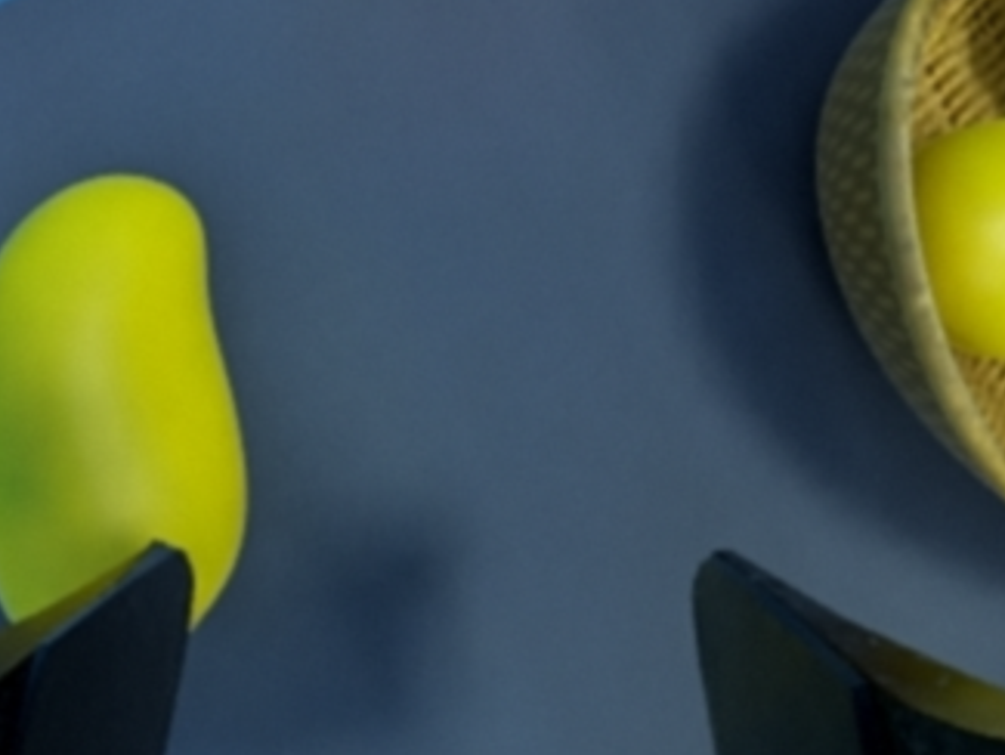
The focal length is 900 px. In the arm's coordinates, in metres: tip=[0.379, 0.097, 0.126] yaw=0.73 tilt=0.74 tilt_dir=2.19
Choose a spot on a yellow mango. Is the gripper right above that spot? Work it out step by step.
Yellow mango: at (153, 456)
Spot straight below the gripper: (399, 457)
Offset right in the image: about -0.055 m
Offset up in the image: about 0.008 m
Image right, in the arm's axes = (cos(yaw), sin(yaw)) = (cos(0.73), sin(0.73)) = (0.745, 0.667)
Image up, in the arm's axes = (-sin(yaw), cos(yaw)) = (-0.667, 0.745)
Move = offset right * image right + offset up * image up = -0.055 * (0.745, 0.667) + 0.008 * (-0.667, 0.745) = (-0.046, -0.031) m
New position = tip + move = (0.379, 0.097) + (-0.046, -0.031) = (0.333, 0.066) m
Length of the move = sqrt((-0.046)^2 + (-0.031)^2) = 0.055 m
Lined up (within 0.02 m)? 0.055 >= 0.02, so no
